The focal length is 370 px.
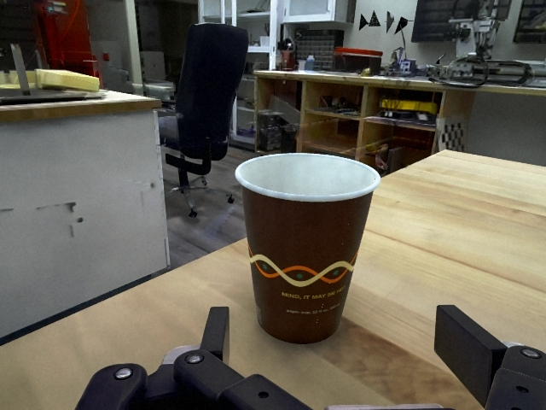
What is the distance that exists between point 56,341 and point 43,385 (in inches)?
1.41

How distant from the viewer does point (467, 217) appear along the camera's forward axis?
1.454 ft

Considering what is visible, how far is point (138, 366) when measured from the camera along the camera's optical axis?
4.04 inches

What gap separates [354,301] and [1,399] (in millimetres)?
226

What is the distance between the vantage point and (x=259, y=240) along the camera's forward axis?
0.216 m

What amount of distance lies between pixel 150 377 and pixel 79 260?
150.1 cm

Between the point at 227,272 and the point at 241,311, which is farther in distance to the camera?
the point at 227,272

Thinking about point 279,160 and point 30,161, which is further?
point 30,161

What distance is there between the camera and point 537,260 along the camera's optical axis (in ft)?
1.148

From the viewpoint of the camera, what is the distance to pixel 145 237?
1.609 metres

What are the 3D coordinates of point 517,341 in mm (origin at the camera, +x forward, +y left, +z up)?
(248, -164, -91)

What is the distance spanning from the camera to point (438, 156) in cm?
72.0

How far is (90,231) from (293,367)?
1.396 metres

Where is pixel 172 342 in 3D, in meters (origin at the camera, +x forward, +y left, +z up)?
(0.238, 0.065, -0.089)

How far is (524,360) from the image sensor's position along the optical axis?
0.351 feet

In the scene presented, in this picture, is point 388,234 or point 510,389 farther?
point 388,234

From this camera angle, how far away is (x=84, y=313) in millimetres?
263
